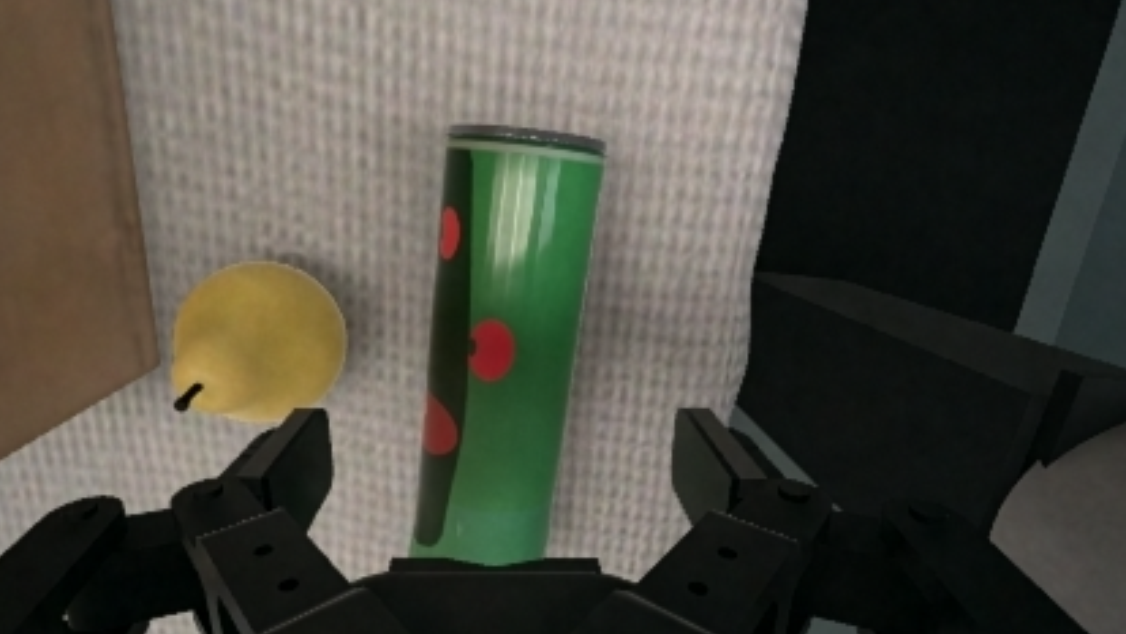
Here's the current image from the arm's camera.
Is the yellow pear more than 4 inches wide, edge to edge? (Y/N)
N
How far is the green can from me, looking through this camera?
roughly 9.0 inches
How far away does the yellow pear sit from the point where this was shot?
roughly 9.0 inches
